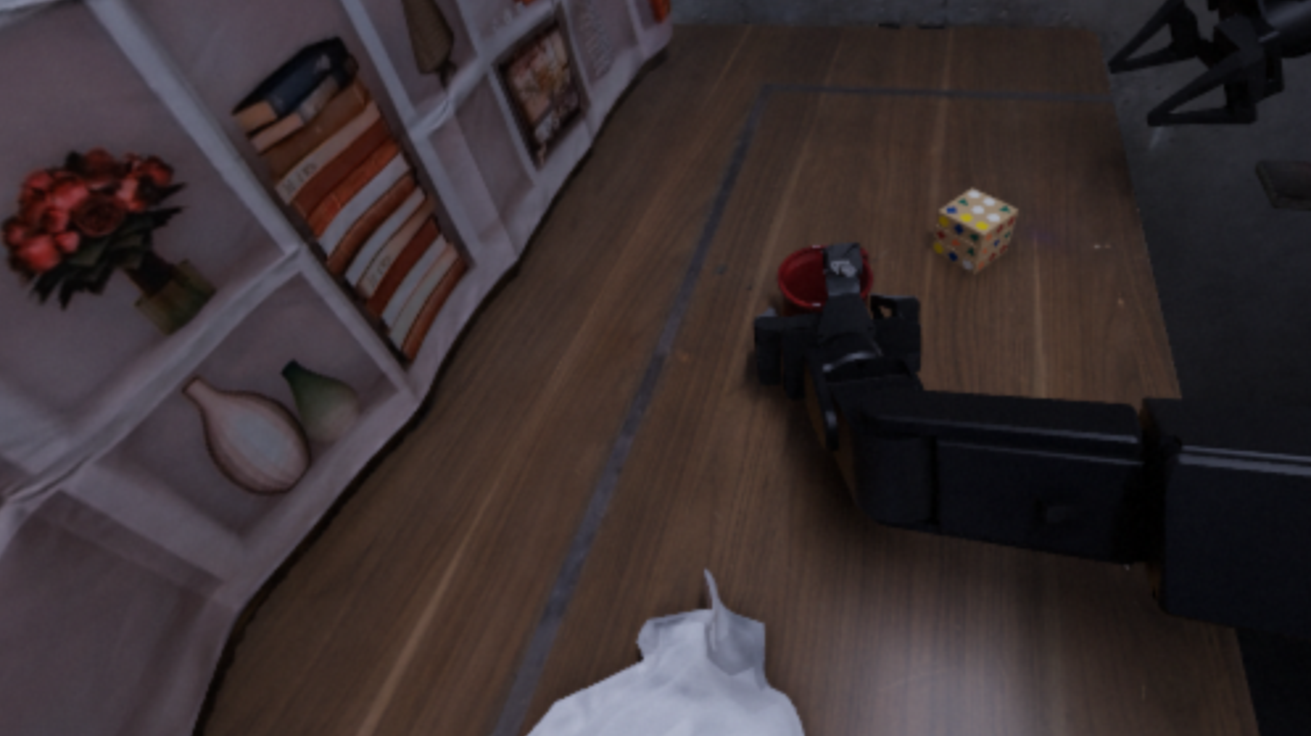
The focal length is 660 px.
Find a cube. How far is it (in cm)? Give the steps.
Location: (972, 238)
Edge pixels: (955, 266), (990, 195)
Apparent size = √((990 − 955)² + (266 − 195)²) = 79 px
True size ≈ 8.2 cm
Distance = focal length × true size / apparent size = 660 × 8.2 / 79 = 68.5 cm
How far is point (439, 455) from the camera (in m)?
0.622
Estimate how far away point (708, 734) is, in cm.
40.4
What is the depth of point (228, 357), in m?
0.462
